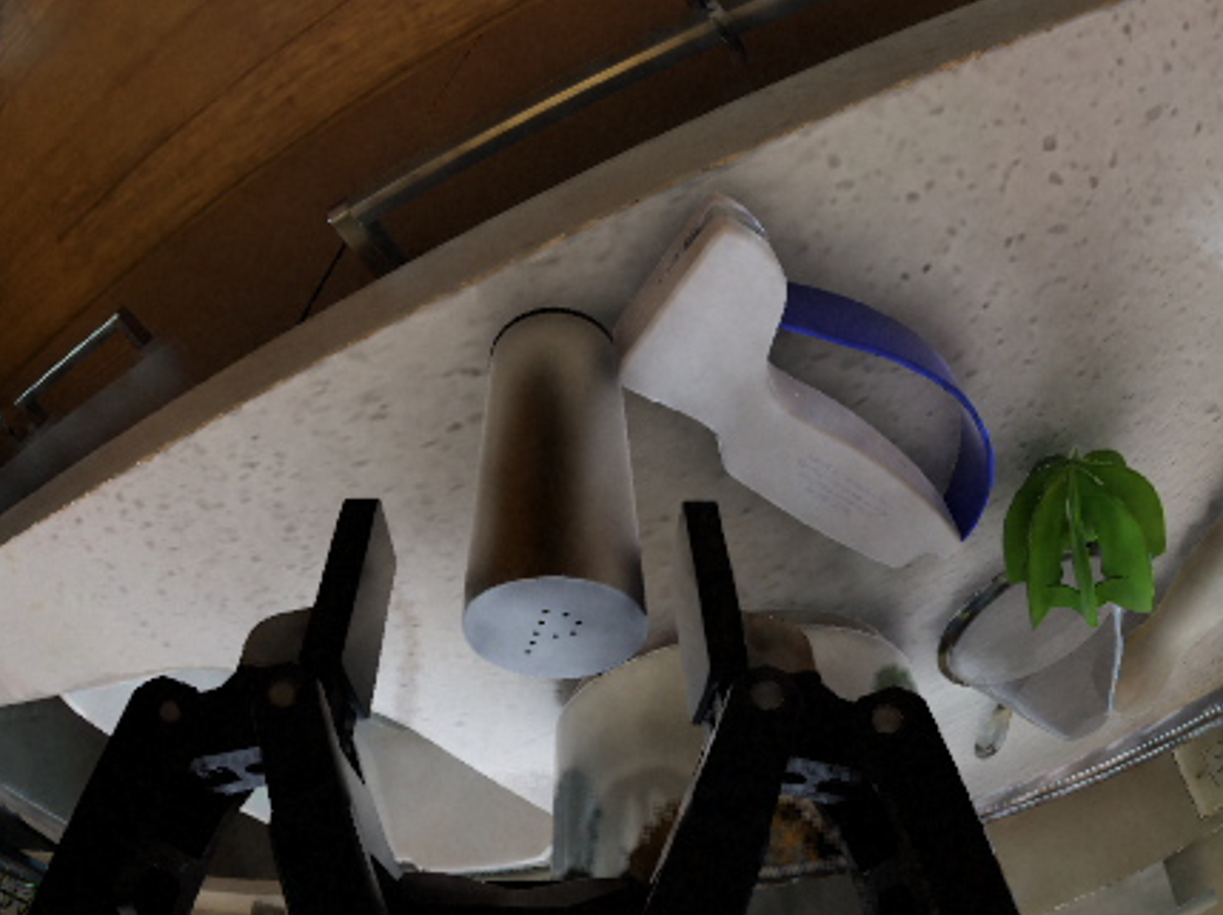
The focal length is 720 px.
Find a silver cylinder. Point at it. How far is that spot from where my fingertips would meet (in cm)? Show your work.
Where the fingertips would meet: pixel (530, 517), depth ~ 14.2 cm
Silver cylinder: pixel (523, 617), depth ~ 11.4 cm
Ahead = object depth - fingertip depth = 11.4 - 14.2 = -2.8 cm
Right of the fingertips ~ 0.0 cm
Down from the fingertips ~ 1.1 cm
Total distance = sqrt(ahead**2 + right**2 + down**2) = sqrt((-2.8)**2 + 0.0**2 + 1.1**2) = 3.0 cm
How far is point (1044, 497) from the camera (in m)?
0.181
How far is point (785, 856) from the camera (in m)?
0.166
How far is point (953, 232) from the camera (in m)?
0.159
